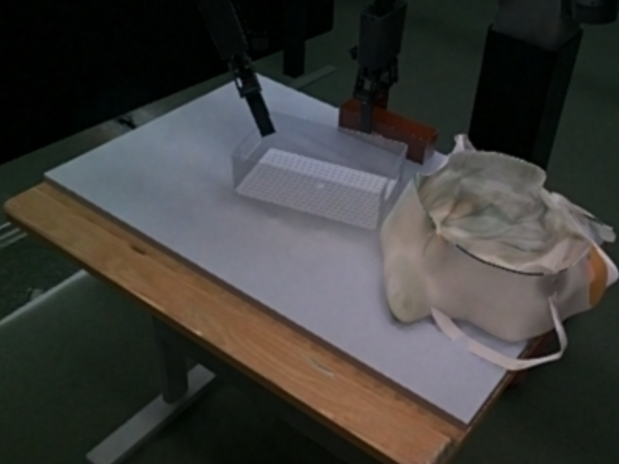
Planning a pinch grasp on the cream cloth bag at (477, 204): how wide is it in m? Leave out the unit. 0.29
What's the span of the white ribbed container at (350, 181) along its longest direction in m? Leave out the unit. 0.27
